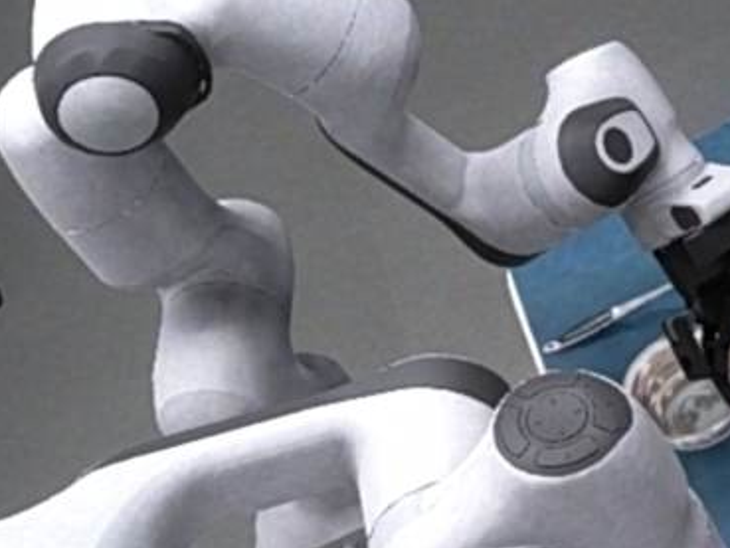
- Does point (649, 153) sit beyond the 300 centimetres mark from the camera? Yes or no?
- no
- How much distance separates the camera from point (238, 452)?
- 92.7 centimetres
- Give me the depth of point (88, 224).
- 128.6 centimetres
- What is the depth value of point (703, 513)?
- 89.7 centimetres
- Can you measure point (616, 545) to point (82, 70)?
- 51.4 centimetres
